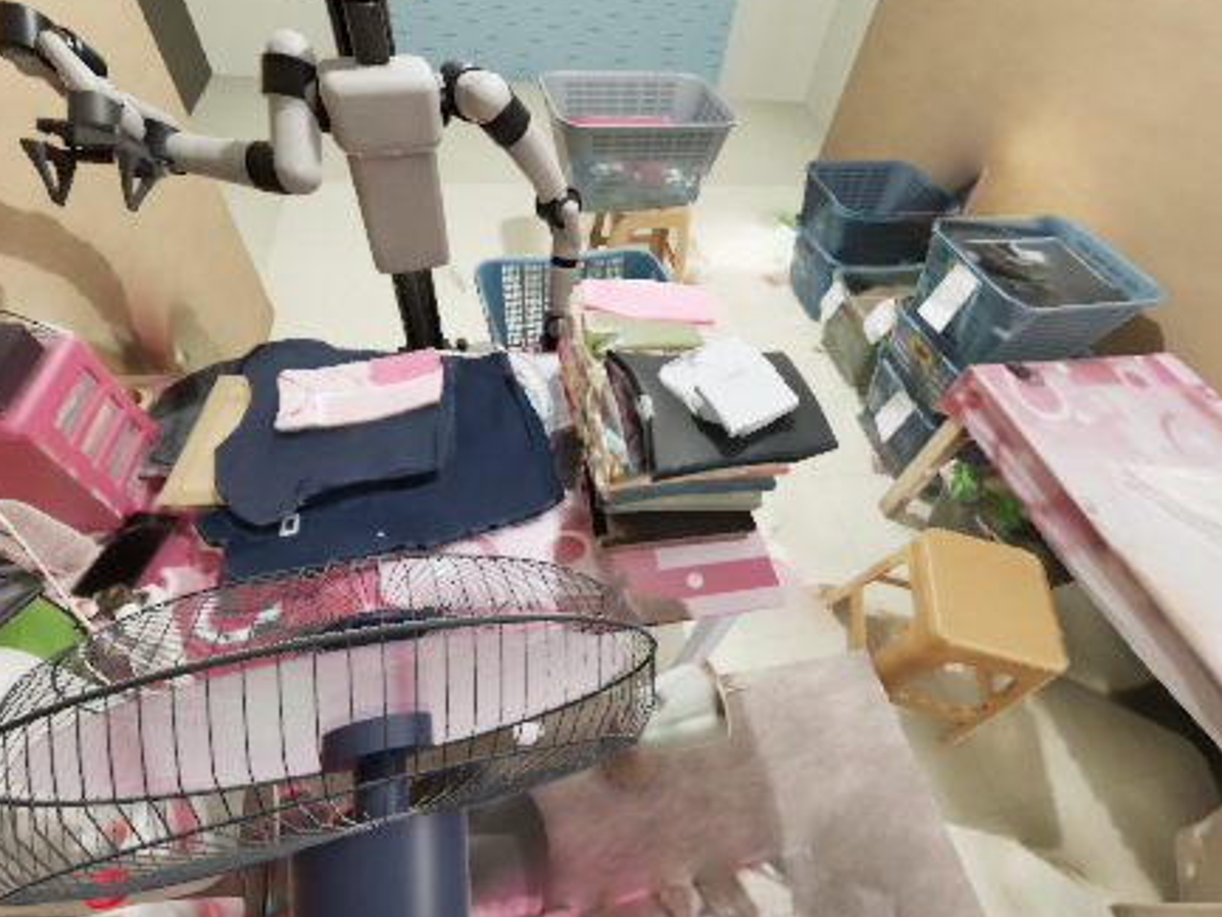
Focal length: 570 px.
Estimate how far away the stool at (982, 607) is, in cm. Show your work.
True size ≈ 44.2 cm
Opposite edges: (878, 677), (1043, 568)
Size in the image = √((1043 − 878)² + (677 − 568)²) = 198 px
Distance from the camera = focal length × true size ÷ size in the image = 570 × 44.2 ÷ 198 = 127.2 cm
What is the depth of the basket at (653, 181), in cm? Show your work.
True size ≈ 57.0 cm
Opposite edges: (553, 142), (725, 142)
Size in the image = 725 − 553 = 172 px
Distance from the camera = focal length × true size ÷ size in the image = 570 × 57.0 ÷ 172 = 188.9 cm
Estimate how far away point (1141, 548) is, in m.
1.175
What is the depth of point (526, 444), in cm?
109.6
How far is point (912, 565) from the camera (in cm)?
131.4
